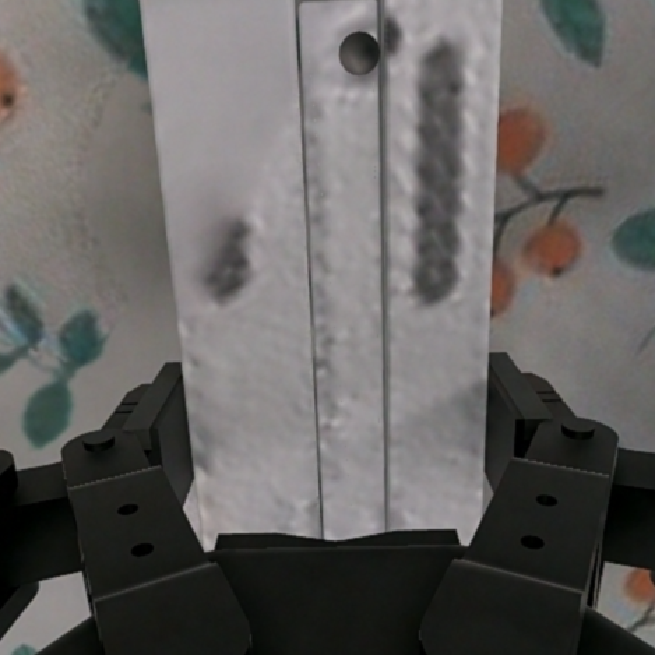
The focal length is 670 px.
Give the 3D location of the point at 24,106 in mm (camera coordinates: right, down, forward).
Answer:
(-89, -65, 197)

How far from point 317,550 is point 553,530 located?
28 millimetres

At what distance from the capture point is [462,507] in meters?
0.14

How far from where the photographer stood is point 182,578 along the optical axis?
0.212ft

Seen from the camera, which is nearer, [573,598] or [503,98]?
[573,598]

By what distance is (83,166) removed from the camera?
203 mm

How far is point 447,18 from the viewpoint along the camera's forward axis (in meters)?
0.11

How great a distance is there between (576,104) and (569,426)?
0.423 feet

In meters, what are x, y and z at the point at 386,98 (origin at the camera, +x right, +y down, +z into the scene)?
(0.010, -0.040, 0.118)

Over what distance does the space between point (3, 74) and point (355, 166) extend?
0.427ft

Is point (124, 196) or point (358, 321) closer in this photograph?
point (358, 321)

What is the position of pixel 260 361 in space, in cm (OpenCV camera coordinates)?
(-1.3, 0.7, 13.3)

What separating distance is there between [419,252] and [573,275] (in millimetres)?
108

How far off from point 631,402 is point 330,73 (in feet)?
0.54

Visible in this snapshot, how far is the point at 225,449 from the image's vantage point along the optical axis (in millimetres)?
139

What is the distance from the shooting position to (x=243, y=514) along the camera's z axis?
14.4cm

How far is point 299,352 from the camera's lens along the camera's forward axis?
5.21 inches

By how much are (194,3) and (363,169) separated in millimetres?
40

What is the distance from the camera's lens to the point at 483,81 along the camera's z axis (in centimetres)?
11.7

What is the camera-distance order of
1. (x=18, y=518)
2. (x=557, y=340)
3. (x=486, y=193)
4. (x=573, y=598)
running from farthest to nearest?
(x=557, y=340) > (x=486, y=193) > (x=18, y=518) > (x=573, y=598)

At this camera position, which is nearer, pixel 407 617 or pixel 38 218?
pixel 407 617

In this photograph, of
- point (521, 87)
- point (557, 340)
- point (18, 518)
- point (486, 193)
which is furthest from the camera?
point (557, 340)

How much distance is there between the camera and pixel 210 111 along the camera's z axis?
0.12m
